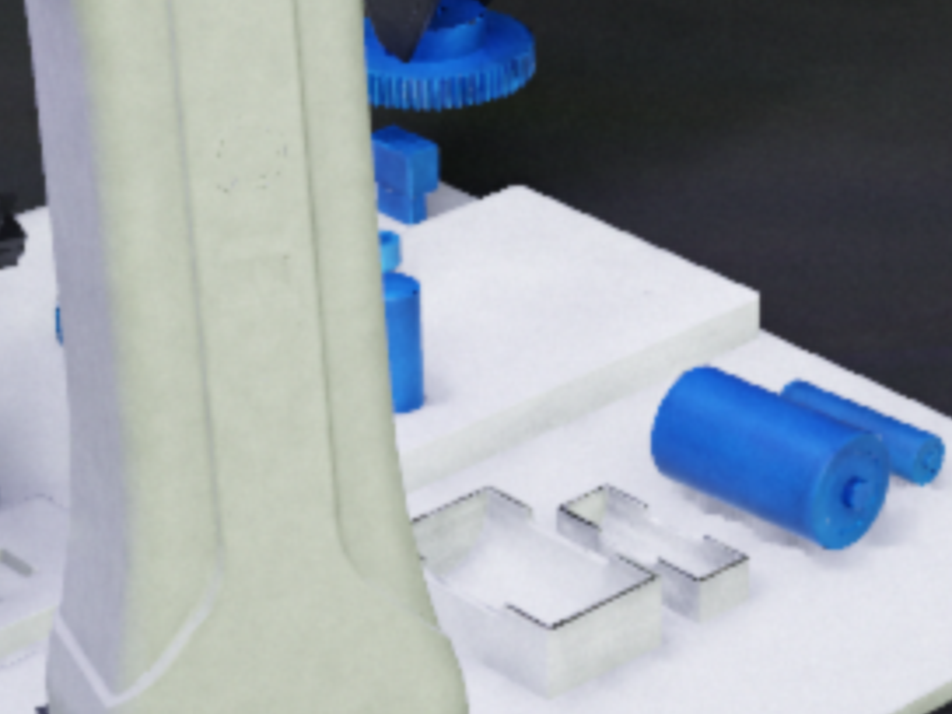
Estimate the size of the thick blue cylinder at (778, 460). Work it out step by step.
True size ~ 6.5 cm
Edge pixels: (658, 409), (881, 504)
Apparent size = sqrt((881 - 658)**2 + (504 - 409)**2) = 242 px
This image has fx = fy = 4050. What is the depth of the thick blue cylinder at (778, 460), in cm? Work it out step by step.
Depth = focal length * true size / apparent size = 4050 * 6.5 / 242 = 108.8 cm
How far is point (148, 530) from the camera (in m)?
0.669
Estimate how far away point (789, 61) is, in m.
1.388
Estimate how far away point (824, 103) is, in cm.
135.6
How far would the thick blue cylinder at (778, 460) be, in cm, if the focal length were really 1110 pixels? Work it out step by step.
Depth = focal length * true size / apparent size = 1110 * 6.5 / 242 = 29.8 cm
